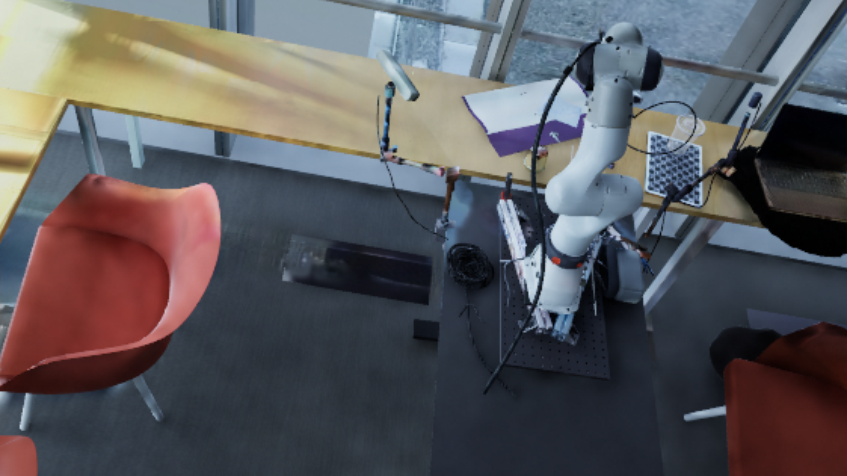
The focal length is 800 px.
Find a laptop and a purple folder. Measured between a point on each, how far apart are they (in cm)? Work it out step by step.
Laptop: at (803, 179), depth ≈ 273.1 cm
Purple folder: at (508, 118), depth ≈ 273.8 cm
Difference across the image ≈ 103.6 cm
Depth difference = 273.8 - 273.1 = 0.7 cm
Straight-line distance = √(difference across the image² + depth difference²) = √(103.6² + 0.7²) = 103.6 cm
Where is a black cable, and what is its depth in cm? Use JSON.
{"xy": [467, 281], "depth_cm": 226.9}
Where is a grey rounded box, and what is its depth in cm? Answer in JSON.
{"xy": [615, 280], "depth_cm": 229.7}
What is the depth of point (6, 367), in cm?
223.7
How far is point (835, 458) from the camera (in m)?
2.481
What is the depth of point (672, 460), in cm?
288.7
